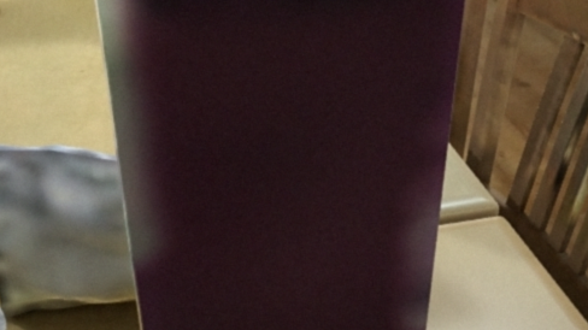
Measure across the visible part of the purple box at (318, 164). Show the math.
Real size ~ 20.2 cm
Opposite edges: (121, 192), (448, 147)
Size in pixels = sqrt((448 - 121)**2 + (192 - 147)**2) = 330 px
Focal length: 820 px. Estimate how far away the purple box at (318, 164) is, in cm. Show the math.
Depth = focal length * real size / size in pixels = 820 * 20.2 / 330 = 50.2 cm
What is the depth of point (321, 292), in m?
0.551
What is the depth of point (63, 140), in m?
0.905
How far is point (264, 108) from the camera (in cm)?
46.5
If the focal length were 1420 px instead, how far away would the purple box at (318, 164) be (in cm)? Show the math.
Depth = focal length * real size / size in pixels = 1420 * 20.2 / 330 = 86.9 cm
